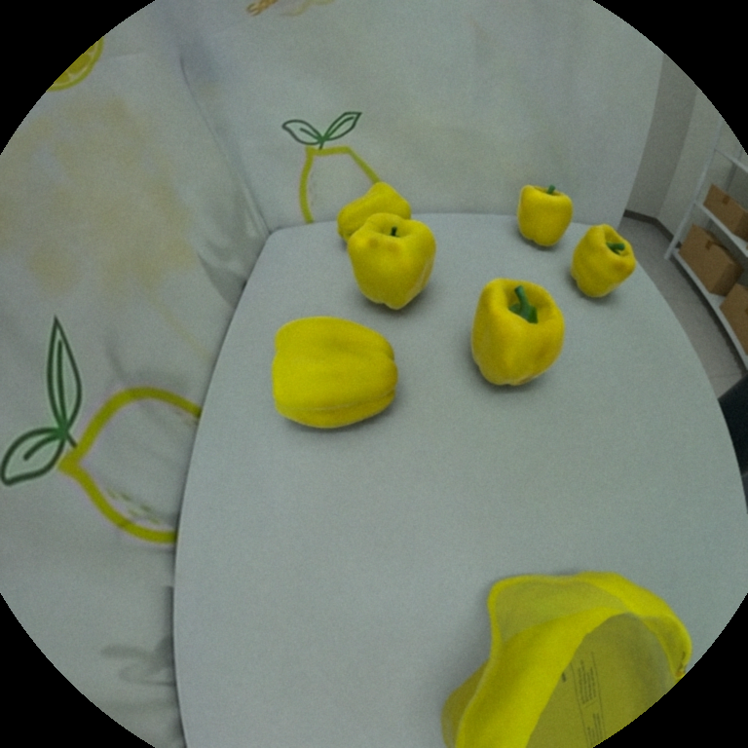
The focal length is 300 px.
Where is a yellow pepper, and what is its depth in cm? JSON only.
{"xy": [320, 352], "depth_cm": 18.2}
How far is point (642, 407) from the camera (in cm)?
20.3
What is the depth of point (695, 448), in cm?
16.7
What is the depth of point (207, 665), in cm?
12.5
